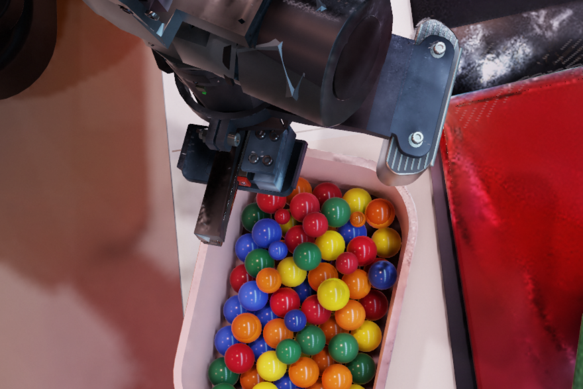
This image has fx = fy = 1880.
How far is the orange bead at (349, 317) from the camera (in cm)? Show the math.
Actual size ≈ 1.7 cm
Edge pixels: (339, 326), (362, 306)
Size in pixels = √((362 − 339)² + (326 − 306)²) = 30 px
Depth = focal length × actual size ÷ size in pixels = 1880 × 1.7 ÷ 30 = 106.5 cm
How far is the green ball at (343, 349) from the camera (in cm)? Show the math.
Actual size ≈ 1.7 cm
Edge pixels: (341, 332), (345, 363)
Size in pixels = √((345 − 341)² + (363 − 332)²) = 31 px
Depth = focal length × actual size ÷ size in pixels = 1880 × 1.7 ÷ 31 = 103.1 cm
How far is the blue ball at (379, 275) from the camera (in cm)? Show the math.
Actual size ≈ 1.6 cm
Edge pixels: (367, 275), (397, 275)
Size in pixels = 397 − 367 = 30 px
Depth = focal length × actual size ÷ size in pixels = 1880 × 1.6 ÷ 30 = 100.3 cm
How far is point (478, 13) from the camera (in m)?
1.092
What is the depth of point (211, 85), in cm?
85.9
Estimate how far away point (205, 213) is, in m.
0.896
